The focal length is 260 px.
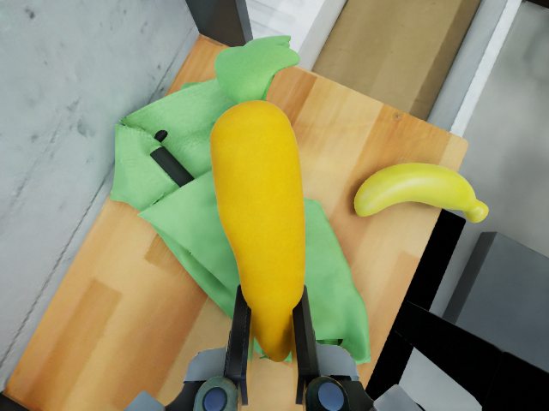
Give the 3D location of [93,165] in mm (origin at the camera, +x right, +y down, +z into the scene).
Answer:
(-130, -29, 186)

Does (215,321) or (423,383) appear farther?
(423,383)

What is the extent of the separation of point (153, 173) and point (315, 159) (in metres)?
0.126

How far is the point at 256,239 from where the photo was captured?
0.095 m

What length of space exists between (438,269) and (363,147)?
0.593 m

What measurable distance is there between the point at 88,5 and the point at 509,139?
41.13 inches

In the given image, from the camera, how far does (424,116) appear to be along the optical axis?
0.296m

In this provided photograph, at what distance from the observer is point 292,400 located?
19.3cm

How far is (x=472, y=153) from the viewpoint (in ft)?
2.577

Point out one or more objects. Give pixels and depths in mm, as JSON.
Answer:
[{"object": "orange carrot", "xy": [244, 199], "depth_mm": 97}, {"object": "yellow banana", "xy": [409, 179], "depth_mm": 176}]

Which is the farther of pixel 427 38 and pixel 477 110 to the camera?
pixel 477 110

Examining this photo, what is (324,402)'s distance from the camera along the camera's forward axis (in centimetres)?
6.9

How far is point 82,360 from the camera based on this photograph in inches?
7.82

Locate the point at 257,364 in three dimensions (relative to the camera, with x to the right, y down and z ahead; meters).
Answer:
(-0.013, 0.120, 0.196)

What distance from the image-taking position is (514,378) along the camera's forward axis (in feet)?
1.082

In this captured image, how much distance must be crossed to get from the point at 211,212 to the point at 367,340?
13.9 cm

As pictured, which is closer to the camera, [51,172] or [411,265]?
[51,172]

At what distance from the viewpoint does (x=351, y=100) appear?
0.218m
